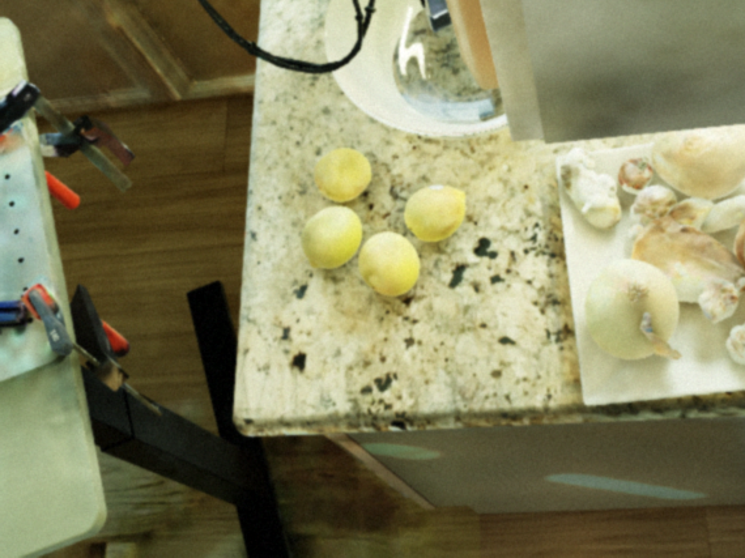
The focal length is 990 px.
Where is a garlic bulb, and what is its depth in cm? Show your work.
Pixel: (714, 294)
Endpoints: (720, 282), (734, 310)
Size in pixels = √((734 - 720)² + (310 - 282)²) = 31 px
Physical size ≈ 2.9 cm
Depth = focal length · physical size / size in pixels = 990 · 2.9 / 31 = 92.6 cm
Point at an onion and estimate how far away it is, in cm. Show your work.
Pixel: (641, 302)
Endpoints: (627, 258), (634, 359)
Size in pixels = √((634 - 627)² + (359 - 258)²) = 101 px
Physical size ≈ 9.4 cm
Depth = focal length · physical size / size in pixels = 990 · 9.4 / 101 = 92.1 cm
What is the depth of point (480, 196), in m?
1.077
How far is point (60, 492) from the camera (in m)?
1.037
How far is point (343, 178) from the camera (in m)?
1.058
